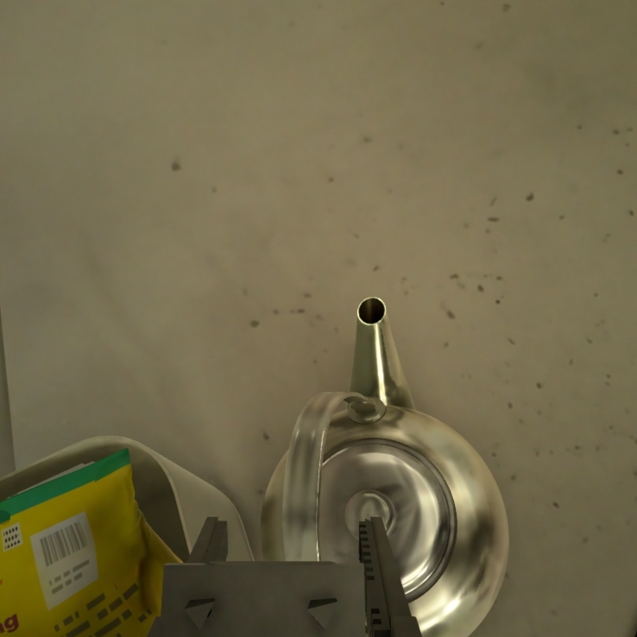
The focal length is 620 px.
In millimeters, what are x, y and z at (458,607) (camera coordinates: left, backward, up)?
(-61, -271, -125)

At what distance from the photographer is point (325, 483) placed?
0.956 ft

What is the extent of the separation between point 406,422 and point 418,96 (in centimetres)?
27.6

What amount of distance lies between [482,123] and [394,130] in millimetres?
64

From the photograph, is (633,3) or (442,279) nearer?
(442,279)

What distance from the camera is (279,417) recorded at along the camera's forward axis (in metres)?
0.408

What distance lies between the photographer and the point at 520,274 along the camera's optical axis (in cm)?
40.2

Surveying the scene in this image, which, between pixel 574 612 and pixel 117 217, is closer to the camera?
pixel 574 612

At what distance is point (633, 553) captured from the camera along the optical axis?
33.3 cm

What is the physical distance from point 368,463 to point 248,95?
345mm

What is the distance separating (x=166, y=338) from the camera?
449mm

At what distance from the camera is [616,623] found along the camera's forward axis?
32.4 centimetres

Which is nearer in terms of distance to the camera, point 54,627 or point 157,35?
point 54,627

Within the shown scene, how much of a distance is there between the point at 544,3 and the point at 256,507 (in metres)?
0.423

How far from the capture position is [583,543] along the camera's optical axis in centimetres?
34.0

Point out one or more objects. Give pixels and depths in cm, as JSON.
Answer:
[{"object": "steel kettle", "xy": [382, 381], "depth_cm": 32.3}]

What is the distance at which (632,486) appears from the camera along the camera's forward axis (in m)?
0.344

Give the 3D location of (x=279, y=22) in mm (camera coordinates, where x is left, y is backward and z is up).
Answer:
(34, -532, 255)
